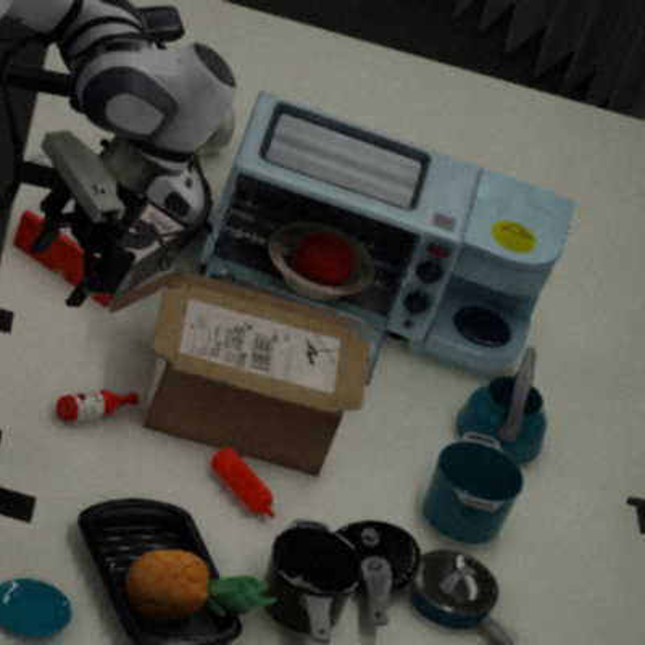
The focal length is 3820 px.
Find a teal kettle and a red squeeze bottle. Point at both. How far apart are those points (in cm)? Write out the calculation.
Teal kettle: at (513, 424), depth ≈ 494.4 cm
Red squeeze bottle: at (255, 492), depth ≈ 477.7 cm
Offset across the image ≈ 34.9 cm
Depth offset = 494.4 − 477.7 = 16.7 cm
Distance = √(offset across the image² + depth offset²) = √(34.9² + 16.7²) = 38.7 cm
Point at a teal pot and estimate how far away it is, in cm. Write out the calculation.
Location: (491, 491)
Edge pixels: (433, 471), (512, 508)
Size in the image = √((512 − 433)² + (508 − 471)²) = 87 px
Actual size ≈ 11.0 cm
Distance from the camera = focal length × actual size / size in the image = 3820 × 11.0 / 87 = 483.0 cm
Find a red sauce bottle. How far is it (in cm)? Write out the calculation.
Location: (100, 408)
Edge pixels: (56, 410), (138, 398)
Size in the image = √((138 − 56)² + (410 − 398)²) = 83 px
Actual size ≈ 11.1 cm
Distance from the camera = focal length × actual size / size in the image = 3820 × 11.1 / 83 = 510.9 cm
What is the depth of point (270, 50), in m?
5.580
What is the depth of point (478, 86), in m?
5.651
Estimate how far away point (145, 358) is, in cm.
497.2
